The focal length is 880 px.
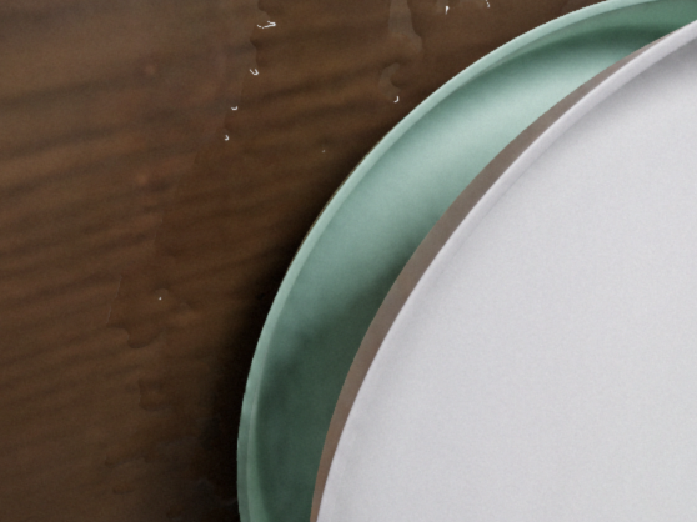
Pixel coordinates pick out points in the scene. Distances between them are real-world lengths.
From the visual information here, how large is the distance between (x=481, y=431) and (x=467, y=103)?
0.070 metres

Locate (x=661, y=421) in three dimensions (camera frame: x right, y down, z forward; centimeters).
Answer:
(6.0, 3.1, 17.2)

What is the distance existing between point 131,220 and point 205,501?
7.0cm

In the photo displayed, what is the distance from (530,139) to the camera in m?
0.126

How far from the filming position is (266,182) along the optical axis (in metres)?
0.181

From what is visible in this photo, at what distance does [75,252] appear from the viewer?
172 mm

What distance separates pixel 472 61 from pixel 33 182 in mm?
93

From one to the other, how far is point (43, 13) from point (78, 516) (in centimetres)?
10.7

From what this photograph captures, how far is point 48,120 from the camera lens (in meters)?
0.164

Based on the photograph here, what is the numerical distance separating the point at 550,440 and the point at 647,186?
4.8cm

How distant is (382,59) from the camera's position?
0.598 ft

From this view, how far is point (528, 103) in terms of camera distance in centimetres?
19.2

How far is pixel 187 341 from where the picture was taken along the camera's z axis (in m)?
0.185

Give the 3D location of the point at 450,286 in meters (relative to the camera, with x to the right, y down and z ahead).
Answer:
(0.016, 0.004, 0.146)

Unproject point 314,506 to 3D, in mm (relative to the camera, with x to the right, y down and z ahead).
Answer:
(-5, 39, 135)

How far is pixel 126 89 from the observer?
0.548 ft

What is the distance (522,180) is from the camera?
145 millimetres

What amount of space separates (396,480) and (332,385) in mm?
47
